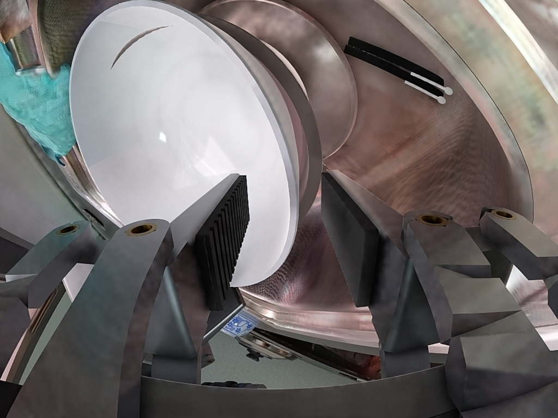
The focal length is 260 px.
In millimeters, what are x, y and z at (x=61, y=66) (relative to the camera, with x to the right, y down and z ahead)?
(-160, -105, 127)

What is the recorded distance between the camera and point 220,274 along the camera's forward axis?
6.0 cm

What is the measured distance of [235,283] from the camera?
0.581 ft

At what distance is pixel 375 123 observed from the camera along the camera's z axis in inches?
9.46

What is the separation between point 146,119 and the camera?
0.678 ft

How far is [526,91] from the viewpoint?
0.119 feet

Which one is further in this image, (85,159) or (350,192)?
(85,159)

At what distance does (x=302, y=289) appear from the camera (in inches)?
12.38

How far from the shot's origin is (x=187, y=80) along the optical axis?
0.185 m

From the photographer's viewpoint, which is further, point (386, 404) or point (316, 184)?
point (316, 184)

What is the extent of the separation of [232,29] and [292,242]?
11.3 cm

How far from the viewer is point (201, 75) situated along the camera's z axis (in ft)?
0.584

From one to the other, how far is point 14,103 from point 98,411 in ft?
0.814

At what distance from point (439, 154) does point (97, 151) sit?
304 mm

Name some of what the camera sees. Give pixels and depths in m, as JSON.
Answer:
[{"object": "black utensils", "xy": [424, 75], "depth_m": 0.174}]

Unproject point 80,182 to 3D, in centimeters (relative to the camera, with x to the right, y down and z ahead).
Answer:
(-28.1, -3.8, 29.9)

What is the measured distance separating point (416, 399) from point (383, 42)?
0.745 ft

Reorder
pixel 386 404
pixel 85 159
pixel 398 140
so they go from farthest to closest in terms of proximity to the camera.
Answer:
pixel 398 140 → pixel 85 159 → pixel 386 404
